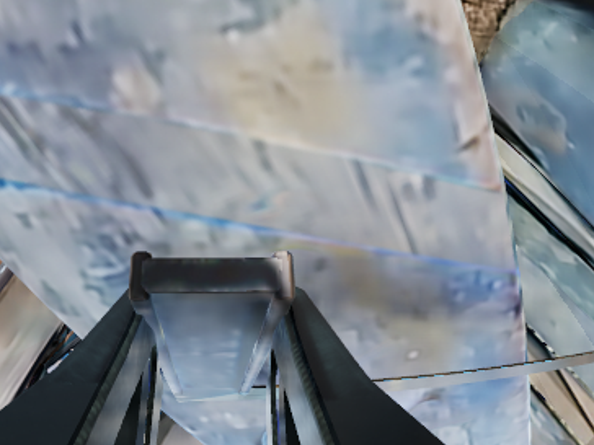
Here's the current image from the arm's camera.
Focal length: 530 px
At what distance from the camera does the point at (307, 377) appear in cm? 6.9
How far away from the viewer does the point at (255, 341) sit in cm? 10.8
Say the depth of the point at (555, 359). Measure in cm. 19.4
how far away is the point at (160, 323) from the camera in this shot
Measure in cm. 9.2
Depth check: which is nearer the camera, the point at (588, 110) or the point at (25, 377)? point at (588, 110)
